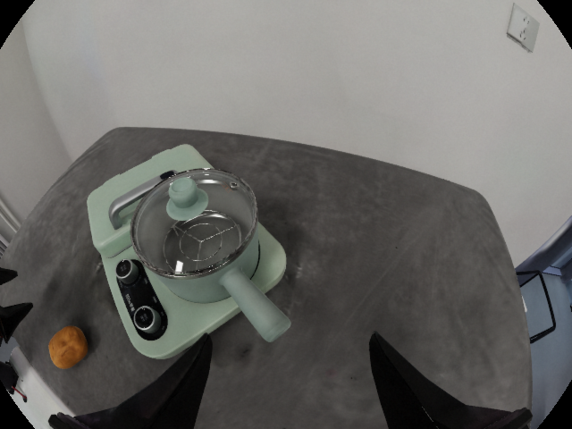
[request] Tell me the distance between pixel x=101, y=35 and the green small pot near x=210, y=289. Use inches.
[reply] 34.2 in
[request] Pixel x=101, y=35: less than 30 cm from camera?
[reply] nope
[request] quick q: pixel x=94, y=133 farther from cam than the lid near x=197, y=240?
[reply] yep
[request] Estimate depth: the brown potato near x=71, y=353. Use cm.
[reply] 19.0 cm
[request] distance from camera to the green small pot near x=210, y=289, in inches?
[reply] 9.2 in
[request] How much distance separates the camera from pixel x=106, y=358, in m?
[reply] 0.229 m
